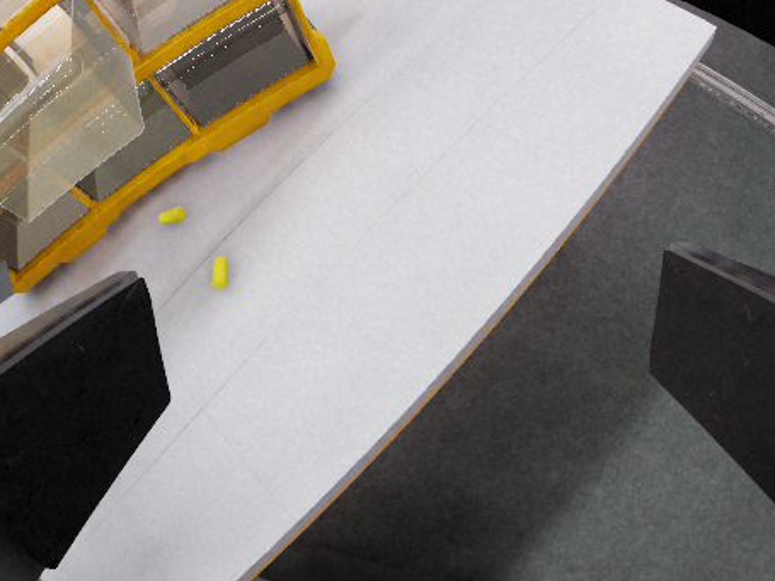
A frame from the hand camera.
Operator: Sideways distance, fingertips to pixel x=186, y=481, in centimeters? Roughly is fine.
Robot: 15 to the left
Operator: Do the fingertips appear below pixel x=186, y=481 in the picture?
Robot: Nope
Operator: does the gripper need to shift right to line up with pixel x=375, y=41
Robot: Nope
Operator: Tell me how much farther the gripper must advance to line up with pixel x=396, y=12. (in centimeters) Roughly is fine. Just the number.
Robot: 42
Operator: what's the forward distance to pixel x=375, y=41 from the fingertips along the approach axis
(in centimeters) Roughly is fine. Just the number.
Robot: 40
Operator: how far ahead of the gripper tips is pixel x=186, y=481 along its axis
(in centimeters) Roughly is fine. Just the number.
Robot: 18
